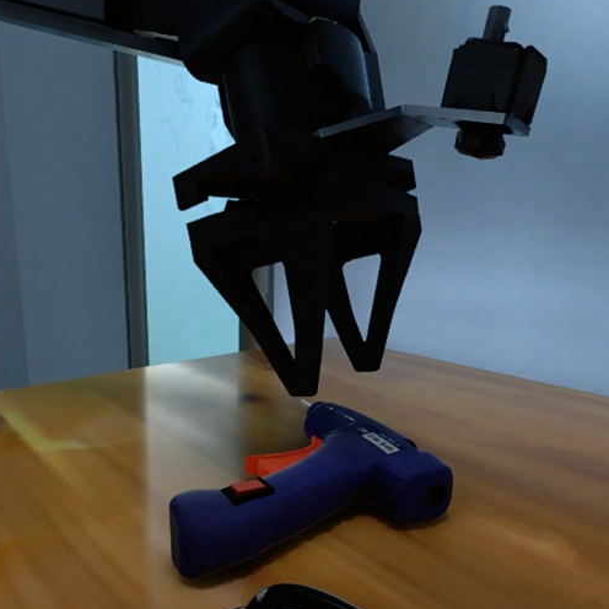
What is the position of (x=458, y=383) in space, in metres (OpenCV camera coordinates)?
(0.125, 0.064, 0.368)

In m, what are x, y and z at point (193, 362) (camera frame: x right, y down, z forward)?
(-0.097, 0.052, 0.418)

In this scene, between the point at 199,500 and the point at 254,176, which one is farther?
the point at 254,176

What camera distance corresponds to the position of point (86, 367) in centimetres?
118.2

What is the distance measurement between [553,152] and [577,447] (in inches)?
9.30

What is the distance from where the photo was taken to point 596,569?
148 millimetres

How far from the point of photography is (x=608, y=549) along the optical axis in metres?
0.158

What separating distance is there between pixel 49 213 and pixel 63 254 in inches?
5.11

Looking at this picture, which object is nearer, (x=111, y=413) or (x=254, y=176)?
(x=254, y=176)

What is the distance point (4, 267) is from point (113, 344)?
2.354ft

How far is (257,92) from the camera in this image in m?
0.199

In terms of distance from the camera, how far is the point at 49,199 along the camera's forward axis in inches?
49.76

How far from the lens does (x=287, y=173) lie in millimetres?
205

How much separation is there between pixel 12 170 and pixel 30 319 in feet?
1.456

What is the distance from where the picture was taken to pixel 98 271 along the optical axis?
1.070 m

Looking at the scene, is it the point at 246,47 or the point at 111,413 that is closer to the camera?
the point at 246,47

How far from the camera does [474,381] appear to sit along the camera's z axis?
14.79 inches
